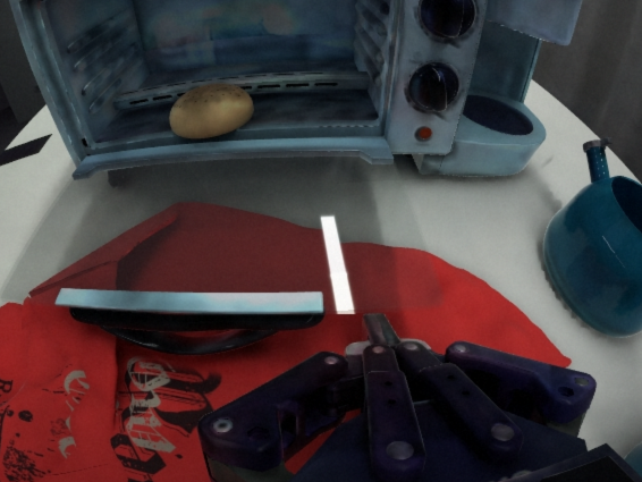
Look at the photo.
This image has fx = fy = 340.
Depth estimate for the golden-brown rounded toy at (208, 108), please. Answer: 217mm
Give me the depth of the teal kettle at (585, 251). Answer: 178mm
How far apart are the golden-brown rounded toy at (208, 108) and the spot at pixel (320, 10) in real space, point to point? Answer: 187mm
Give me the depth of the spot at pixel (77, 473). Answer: 110mm
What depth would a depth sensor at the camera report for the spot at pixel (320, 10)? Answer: 298mm
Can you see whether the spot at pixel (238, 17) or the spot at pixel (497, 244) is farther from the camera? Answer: the spot at pixel (238, 17)
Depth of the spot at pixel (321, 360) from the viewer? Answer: 112mm
